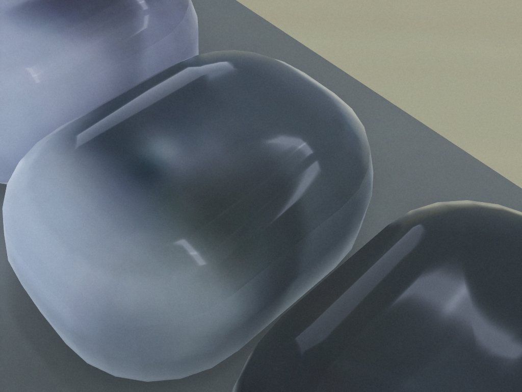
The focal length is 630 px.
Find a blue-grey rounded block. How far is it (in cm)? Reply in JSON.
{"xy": [218, 234], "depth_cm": 16.3}
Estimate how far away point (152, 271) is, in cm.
15.6
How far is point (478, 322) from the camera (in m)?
0.15
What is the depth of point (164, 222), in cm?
16.4
